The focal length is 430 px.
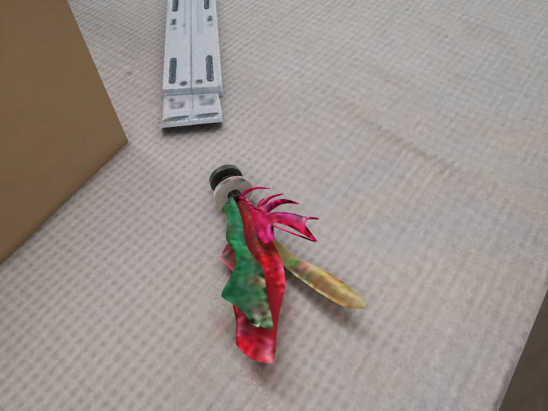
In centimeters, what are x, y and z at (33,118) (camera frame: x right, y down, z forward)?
(-17.6, -6.4, 31.4)

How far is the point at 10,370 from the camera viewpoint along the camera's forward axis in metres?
0.285

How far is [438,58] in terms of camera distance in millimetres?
476

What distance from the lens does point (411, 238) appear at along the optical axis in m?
0.335

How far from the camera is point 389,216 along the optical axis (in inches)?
13.74

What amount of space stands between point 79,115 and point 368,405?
305 mm

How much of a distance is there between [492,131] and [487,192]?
0.078 meters

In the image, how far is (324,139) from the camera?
405 millimetres

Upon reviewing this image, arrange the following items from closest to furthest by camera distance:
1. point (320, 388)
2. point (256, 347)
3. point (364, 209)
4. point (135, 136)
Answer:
point (256, 347)
point (320, 388)
point (364, 209)
point (135, 136)

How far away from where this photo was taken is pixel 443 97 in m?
0.435

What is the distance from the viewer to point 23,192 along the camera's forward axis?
328 millimetres

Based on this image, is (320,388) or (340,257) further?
(340,257)

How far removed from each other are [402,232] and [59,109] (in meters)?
0.284

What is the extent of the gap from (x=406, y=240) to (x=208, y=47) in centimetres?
30.7

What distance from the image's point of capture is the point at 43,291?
31.9 centimetres

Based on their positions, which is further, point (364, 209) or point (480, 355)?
point (364, 209)

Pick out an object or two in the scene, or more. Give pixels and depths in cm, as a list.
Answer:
- white folded laptop stand (198,105): 43.4 cm

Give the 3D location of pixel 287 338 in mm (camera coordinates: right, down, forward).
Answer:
(9, 90, 291)
